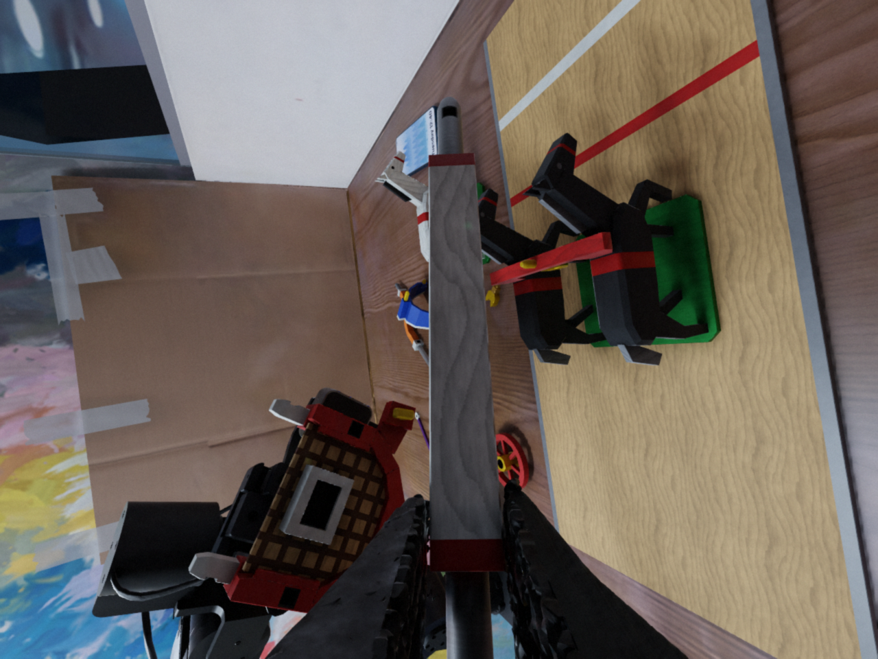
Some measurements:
- Could you tell me the side and height adjustment to line the gripper up with the checkered floor panel at (300, 526)?
- Left by 2.7in, down by 2.3in
- In the direction the gripper is pointing, how far off is the checkered floor panel at (300, 526)?
- ~2.0in
- distance left right from fingers to the red curved toy at (387, 425)?
- Left by 1.4in
